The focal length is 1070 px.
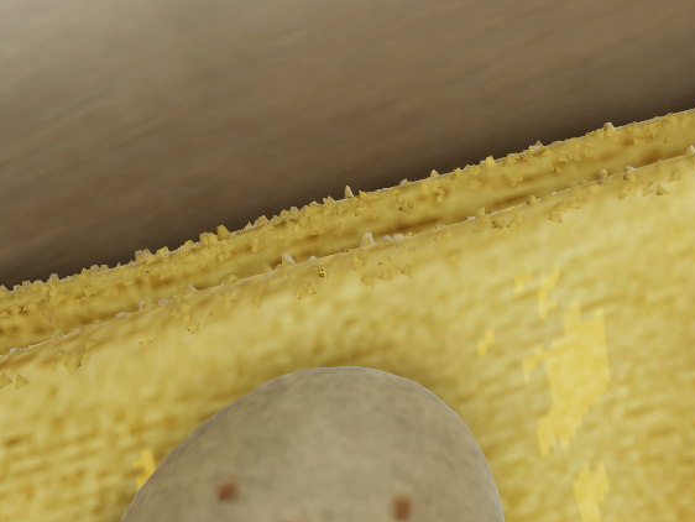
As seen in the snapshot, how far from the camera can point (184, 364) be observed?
0.123 meters

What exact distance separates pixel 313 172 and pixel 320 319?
36mm

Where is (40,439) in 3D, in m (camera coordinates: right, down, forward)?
(-0.034, 0.020, 0.120)

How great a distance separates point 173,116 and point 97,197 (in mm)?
16

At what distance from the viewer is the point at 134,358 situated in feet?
0.405

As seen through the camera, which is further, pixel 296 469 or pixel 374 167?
pixel 374 167

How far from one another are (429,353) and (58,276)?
61mm

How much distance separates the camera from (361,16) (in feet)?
0.501

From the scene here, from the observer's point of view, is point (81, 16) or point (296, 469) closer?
point (296, 469)

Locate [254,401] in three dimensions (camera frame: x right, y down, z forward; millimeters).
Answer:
(-9, 14, 103)

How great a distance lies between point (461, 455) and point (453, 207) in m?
0.052

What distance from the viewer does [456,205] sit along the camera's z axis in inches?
5.71

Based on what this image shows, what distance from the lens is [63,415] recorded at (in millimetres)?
121

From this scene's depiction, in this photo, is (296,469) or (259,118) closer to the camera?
(296,469)

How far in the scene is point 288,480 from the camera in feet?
0.309

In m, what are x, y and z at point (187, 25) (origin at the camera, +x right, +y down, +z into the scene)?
(-0.023, -0.034, 0.153)

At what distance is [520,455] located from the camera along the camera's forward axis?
0.435 feet

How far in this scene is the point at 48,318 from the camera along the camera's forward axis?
14.5 cm

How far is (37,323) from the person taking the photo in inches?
5.72
